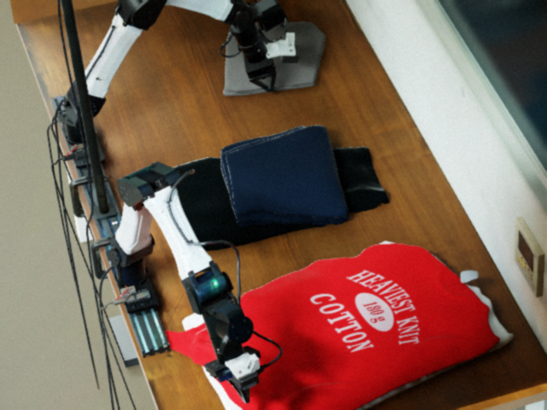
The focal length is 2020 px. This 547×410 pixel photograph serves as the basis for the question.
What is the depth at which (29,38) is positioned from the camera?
510.9 cm

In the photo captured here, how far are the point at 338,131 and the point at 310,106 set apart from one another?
119 mm

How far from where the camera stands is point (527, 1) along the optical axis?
3.909m

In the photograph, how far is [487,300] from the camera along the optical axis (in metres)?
4.303

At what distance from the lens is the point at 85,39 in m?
5.093

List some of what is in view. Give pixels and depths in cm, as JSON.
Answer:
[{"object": "folded dark blue clothes", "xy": [279, 188], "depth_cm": 455.2}]

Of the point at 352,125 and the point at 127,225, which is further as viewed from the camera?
the point at 352,125

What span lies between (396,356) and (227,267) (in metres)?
0.479

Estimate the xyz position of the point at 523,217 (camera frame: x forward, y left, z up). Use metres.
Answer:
(4.139, -0.512, -0.025)

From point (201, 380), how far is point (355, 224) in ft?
1.864

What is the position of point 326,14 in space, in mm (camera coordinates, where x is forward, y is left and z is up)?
(5118, -135, 484)

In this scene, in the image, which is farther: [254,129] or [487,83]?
[254,129]

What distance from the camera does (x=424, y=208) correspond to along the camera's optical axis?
14.963 feet

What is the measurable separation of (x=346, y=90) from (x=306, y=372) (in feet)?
3.136

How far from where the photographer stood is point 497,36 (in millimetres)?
4147

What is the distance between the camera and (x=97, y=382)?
5.192m

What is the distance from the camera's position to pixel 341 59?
4.978 meters

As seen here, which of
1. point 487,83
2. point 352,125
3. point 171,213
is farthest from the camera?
point 352,125
